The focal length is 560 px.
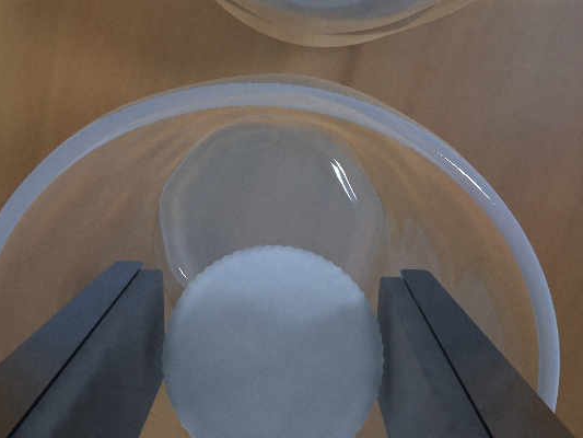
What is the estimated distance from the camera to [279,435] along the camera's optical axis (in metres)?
0.072

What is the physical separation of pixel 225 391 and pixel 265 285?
0.015 metres

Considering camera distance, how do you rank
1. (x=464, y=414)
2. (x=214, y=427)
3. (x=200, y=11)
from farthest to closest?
1. (x=200, y=11)
2. (x=214, y=427)
3. (x=464, y=414)

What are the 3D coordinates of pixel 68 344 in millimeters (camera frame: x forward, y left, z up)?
(58, 23, -13)

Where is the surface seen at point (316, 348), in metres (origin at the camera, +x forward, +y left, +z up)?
(0.075, -0.003, -0.017)

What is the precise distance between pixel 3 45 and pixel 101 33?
0.025 m

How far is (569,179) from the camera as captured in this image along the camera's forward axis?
0.150 metres

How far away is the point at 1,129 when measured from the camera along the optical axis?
0.146 m

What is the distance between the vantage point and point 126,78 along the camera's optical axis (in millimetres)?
143

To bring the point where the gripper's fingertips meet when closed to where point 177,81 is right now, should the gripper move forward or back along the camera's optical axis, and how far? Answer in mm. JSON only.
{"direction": "forward", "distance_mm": 57}

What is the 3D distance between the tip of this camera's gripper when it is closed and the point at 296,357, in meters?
0.012

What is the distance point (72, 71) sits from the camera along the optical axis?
0.142 meters

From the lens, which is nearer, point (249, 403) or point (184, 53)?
point (249, 403)

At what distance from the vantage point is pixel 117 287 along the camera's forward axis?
74 millimetres

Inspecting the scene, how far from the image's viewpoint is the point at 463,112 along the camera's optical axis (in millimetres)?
145

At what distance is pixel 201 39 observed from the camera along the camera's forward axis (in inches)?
5.53

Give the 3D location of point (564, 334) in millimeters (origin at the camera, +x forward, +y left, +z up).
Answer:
(161, -77, -33)

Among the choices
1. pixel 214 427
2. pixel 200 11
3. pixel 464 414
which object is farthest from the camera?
pixel 200 11

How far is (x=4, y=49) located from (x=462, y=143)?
11.9cm

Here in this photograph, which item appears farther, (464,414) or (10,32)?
(10,32)

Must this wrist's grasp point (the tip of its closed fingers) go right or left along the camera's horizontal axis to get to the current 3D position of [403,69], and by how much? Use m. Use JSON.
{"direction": "right", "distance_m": 0.031}

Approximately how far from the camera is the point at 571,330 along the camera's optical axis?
0.161 meters

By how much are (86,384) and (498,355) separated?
0.135 ft

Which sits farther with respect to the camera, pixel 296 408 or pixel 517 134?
pixel 517 134

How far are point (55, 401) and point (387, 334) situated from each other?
4.3 centimetres

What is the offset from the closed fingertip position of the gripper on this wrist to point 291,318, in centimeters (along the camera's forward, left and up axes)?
(-0.9, -0.3, 0.3)
